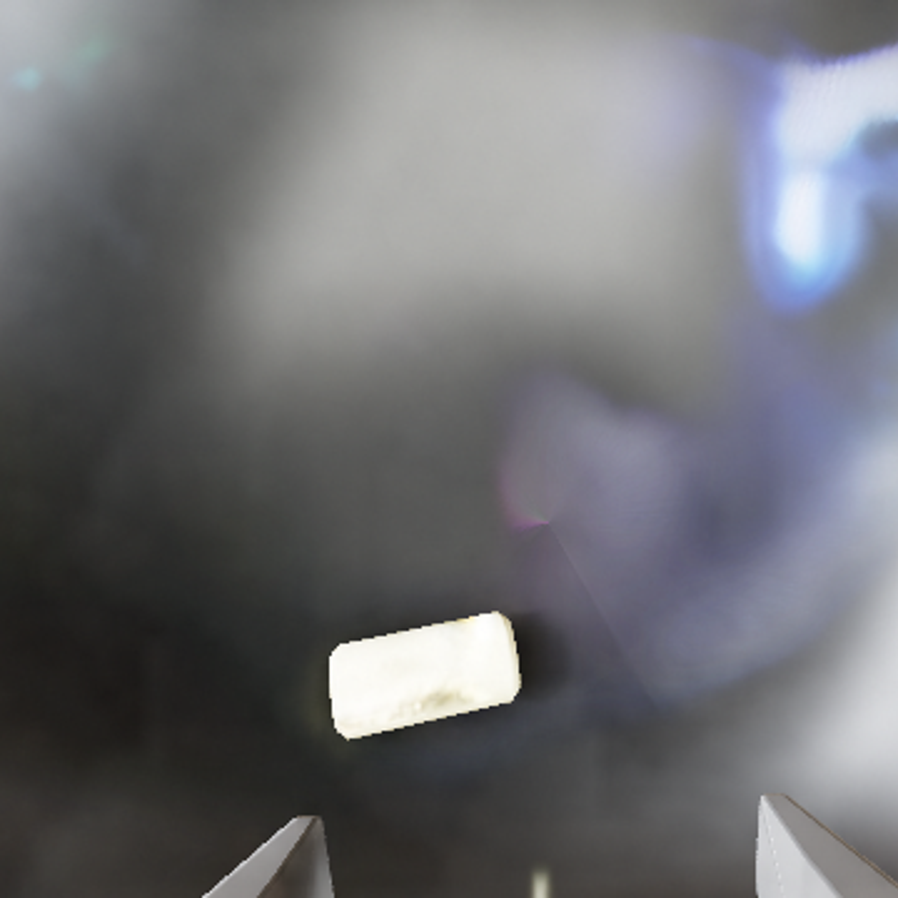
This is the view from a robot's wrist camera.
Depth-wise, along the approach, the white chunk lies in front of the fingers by 82 mm.
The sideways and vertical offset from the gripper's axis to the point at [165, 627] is 83 mm to the left and 21 mm down.
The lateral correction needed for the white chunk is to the left.
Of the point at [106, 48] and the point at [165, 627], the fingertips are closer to the point at [165, 627].
